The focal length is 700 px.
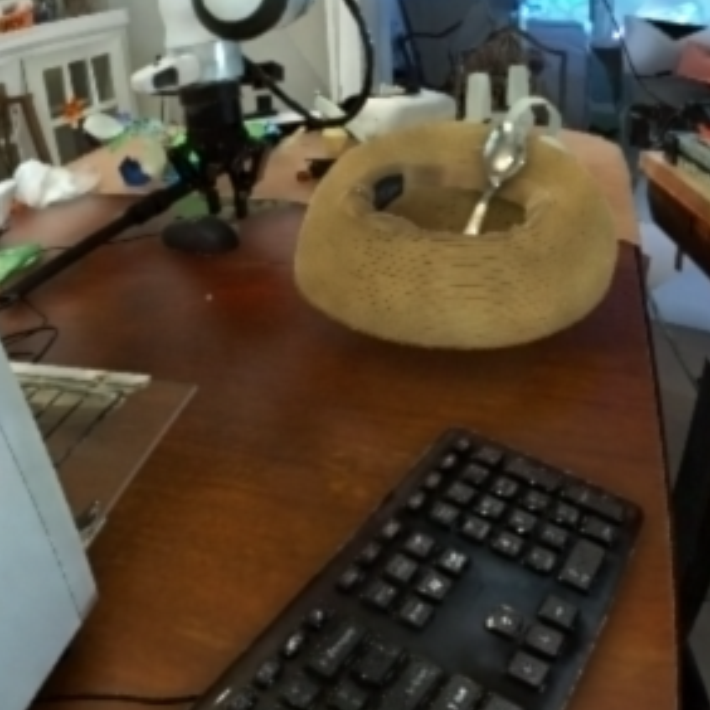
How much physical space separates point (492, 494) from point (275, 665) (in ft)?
0.52

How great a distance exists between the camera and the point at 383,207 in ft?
2.16

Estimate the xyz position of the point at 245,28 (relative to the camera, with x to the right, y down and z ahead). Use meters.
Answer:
(-0.108, -0.325, 0.644)

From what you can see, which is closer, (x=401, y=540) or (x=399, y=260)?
(x=401, y=540)

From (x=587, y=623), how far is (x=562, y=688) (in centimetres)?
4.1

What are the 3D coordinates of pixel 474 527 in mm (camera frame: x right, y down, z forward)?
(62, 89, 354)

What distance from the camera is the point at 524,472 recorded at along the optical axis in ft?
1.28

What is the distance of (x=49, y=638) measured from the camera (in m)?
0.28

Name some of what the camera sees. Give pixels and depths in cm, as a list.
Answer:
- flower decoration (122, 132): 107.7 cm
- crumpled tissue (33, 190): 101.6 cm
- straw hat (535, 240): 52.3 cm

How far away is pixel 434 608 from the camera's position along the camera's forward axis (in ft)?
1.02

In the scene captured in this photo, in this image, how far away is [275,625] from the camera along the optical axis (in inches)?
11.98

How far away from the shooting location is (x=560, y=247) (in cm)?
52.5

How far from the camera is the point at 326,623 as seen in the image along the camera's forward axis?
1.004 ft

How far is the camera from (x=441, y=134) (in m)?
0.69

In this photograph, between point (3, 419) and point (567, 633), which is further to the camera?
point (567, 633)

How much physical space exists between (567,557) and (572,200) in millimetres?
348

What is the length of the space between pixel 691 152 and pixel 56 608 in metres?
0.80

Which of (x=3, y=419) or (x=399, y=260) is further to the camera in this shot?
(x=399, y=260)
